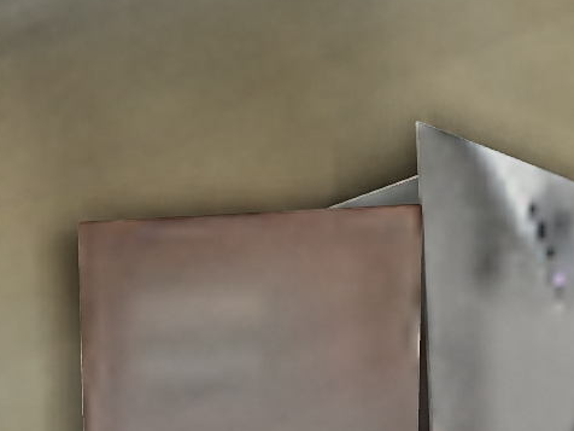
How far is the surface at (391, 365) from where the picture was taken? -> about 110mm
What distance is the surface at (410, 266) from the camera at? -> about 108mm
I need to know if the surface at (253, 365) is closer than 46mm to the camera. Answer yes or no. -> no
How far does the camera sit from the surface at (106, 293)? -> about 107mm
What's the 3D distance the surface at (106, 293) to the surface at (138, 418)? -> about 12mm
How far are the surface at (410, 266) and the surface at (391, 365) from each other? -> about 9mm
